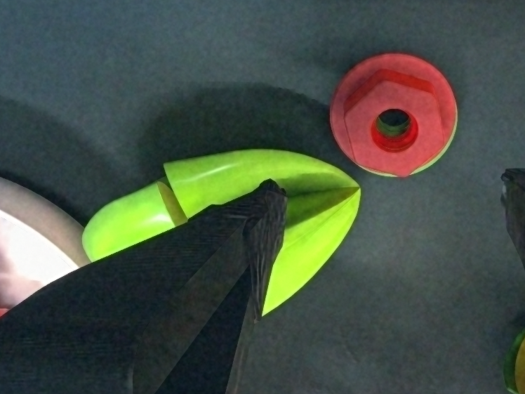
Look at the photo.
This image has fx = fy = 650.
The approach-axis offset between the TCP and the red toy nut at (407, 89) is 0.024 meters.
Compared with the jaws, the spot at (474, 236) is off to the right.
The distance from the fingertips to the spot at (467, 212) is 0.064 meters.
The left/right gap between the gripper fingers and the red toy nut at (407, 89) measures 0.004 meters to the right.
